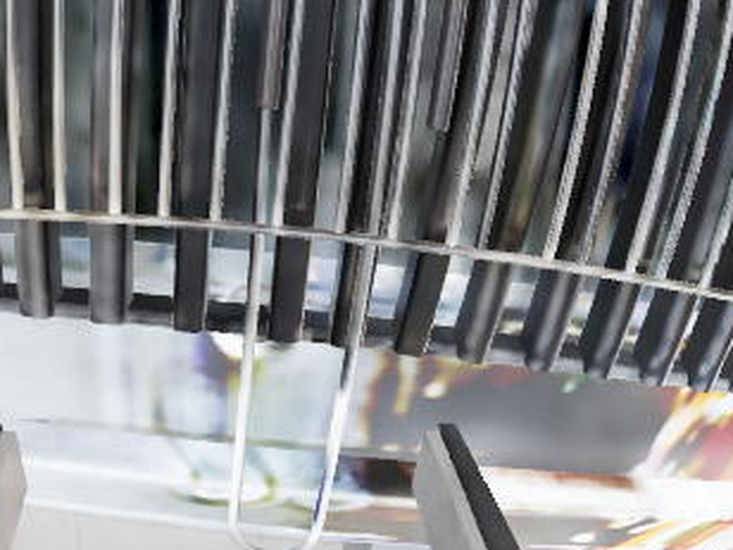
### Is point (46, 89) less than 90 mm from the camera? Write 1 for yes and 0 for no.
0

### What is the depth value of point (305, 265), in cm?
About 21.2 cm.

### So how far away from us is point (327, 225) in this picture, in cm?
Estimated at 25.6 cm.

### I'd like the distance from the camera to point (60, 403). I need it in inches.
It's roughly 10.7 in from the lens.

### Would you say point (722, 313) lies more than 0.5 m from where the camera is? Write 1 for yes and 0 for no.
0

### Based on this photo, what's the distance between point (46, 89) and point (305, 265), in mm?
Just about 98 mm.

